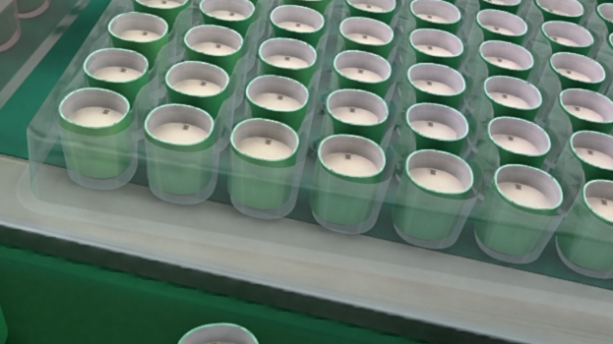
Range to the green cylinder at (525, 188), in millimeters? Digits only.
321
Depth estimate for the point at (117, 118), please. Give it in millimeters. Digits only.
320
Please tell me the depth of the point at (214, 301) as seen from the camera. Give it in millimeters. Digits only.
300
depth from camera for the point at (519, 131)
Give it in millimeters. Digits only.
346
